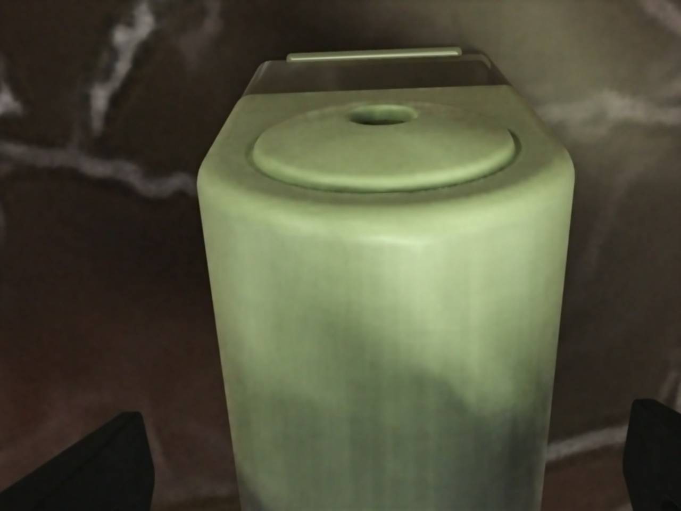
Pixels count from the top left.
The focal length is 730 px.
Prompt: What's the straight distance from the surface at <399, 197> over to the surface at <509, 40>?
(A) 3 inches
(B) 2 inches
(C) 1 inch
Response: A

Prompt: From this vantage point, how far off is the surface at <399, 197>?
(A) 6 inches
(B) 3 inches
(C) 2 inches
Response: B

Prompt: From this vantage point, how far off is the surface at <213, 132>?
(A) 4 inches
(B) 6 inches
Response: B

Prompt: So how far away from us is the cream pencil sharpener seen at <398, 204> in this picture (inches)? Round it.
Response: 3 inches

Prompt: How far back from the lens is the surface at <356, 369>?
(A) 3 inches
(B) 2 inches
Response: A

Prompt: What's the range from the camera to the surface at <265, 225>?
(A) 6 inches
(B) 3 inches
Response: B

